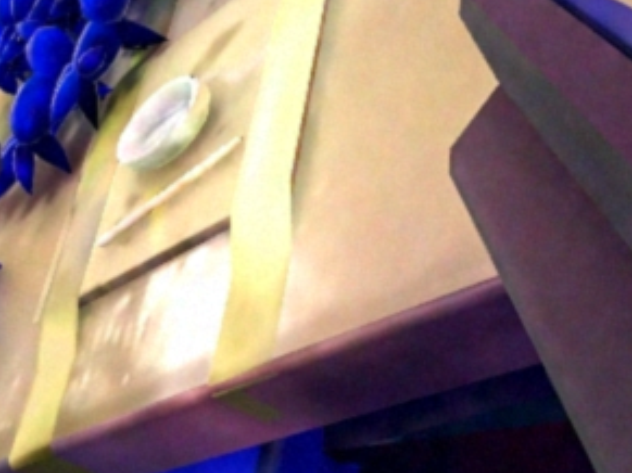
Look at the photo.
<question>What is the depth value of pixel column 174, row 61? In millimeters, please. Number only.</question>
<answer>424</answer>
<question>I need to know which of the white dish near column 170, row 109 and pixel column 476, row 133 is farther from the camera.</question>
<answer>white dish near column 170, row 109</answer>
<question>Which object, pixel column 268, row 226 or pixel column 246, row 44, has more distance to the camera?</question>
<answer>pixel column 246, row 44</answer>
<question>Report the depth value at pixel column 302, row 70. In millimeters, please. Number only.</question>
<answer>337</answer>
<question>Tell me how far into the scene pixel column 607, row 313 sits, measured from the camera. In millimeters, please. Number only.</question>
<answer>76</answer>
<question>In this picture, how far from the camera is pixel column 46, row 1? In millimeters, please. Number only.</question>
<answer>509</answer>
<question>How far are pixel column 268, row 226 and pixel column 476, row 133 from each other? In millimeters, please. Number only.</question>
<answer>203</answer>
